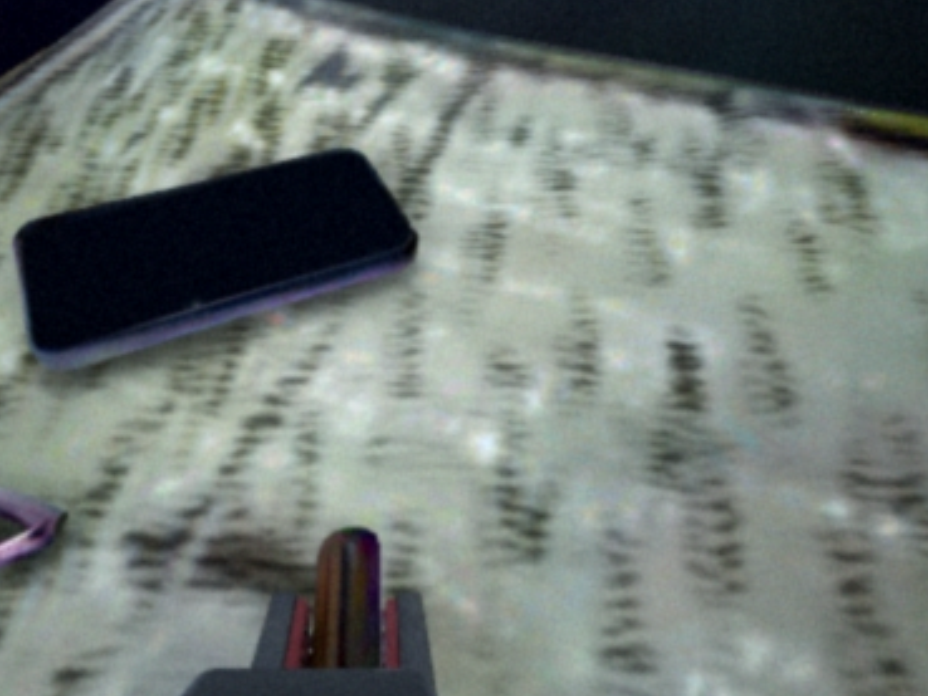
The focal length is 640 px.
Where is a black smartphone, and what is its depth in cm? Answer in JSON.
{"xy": [242, 255], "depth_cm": 23.5}
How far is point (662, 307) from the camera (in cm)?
23.5
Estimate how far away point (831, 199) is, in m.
0.271
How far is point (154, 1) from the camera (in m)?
0.370
